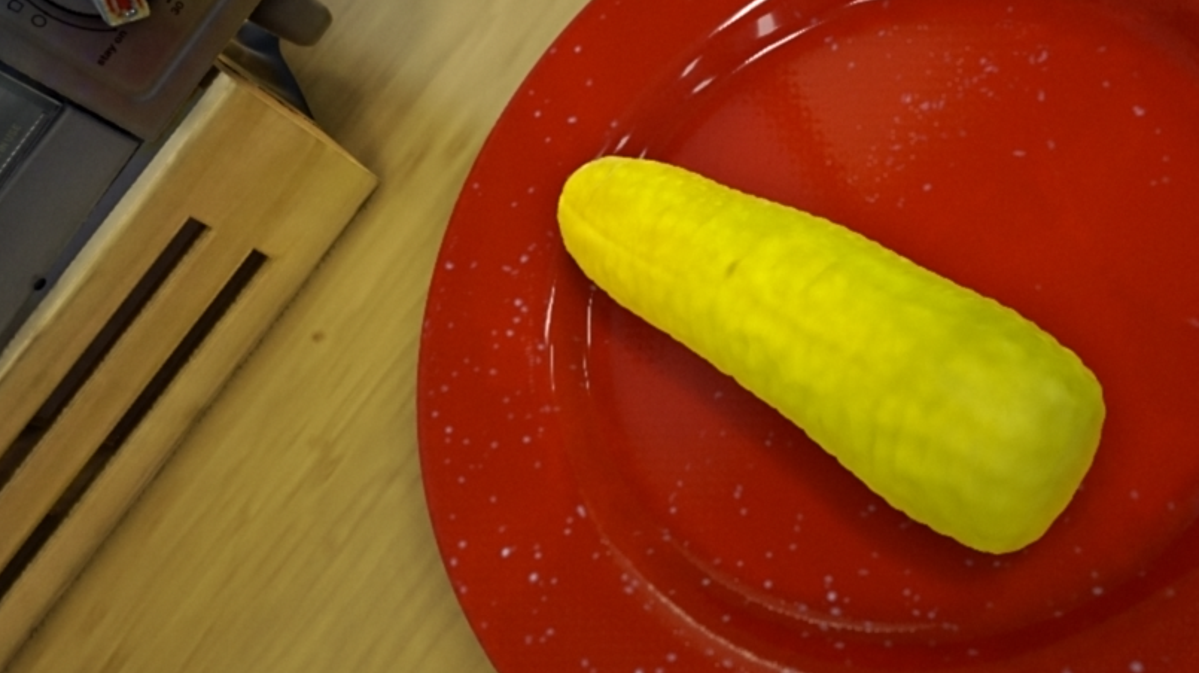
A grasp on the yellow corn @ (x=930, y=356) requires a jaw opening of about 0.042 meters.
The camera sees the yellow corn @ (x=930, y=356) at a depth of 0.162 meters.
